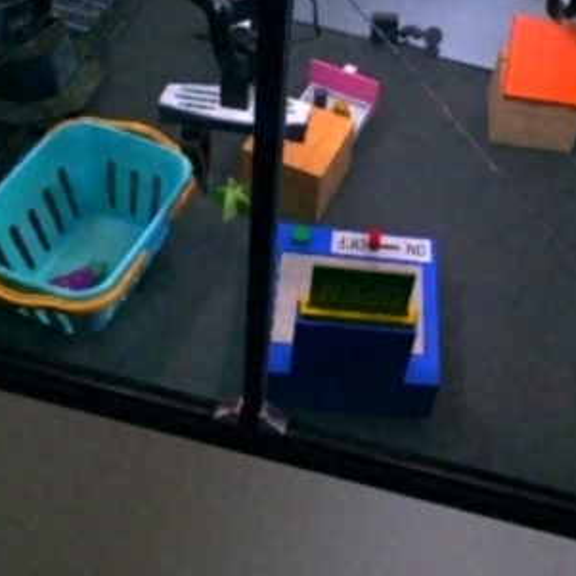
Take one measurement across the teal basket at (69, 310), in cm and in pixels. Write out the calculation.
Real size ≈ 18.7 cm
Edges: (13, 168), (147, 269)
Size in pixels = √((147 - 13)² + (269 - 168)²) = 168 px
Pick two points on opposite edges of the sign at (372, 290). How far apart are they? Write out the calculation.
Real size ≈ 10.0 cm
Edges: (310, 285), (411, 294)
Size in pixels = √((411 - 310)² + (294 - 285)²) = 101 px
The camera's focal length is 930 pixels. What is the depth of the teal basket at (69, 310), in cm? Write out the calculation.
Distance from the camera = focal length · real size / size in pixels = 930 · 18.7 / 168 = 103.5 cm
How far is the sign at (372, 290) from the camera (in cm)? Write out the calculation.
Distance from the camera = focal length · real size / size in pixels = 930 · 10.0 / 101 = 92.1 cm
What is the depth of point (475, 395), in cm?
110.8
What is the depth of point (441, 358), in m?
1.135
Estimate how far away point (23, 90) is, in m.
1.261
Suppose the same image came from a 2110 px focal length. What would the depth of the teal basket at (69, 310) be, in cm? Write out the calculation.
Distance from the camera = focal length · real size / size in pixels = 2110 · 18.7 / 168 = 234.9 cm
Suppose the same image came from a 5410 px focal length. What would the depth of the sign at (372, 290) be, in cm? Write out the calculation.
Distance from the camera = focal length · real size / size in pixels = 5410 · 10.0 / 101 = 535.6 cm
